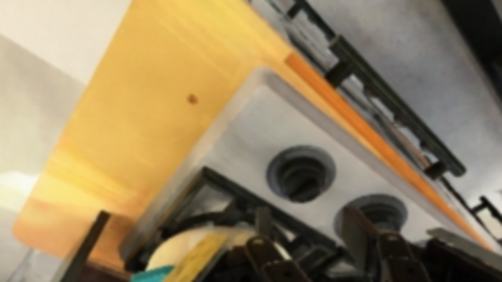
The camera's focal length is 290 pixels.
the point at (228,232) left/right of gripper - left
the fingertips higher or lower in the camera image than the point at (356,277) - higher
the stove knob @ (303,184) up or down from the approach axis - up
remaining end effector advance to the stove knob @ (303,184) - 1.1 in
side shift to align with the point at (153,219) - left: 4.4 in
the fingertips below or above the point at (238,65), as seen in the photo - below
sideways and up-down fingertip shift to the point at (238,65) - left: 1.5 in / up: 3.4 in
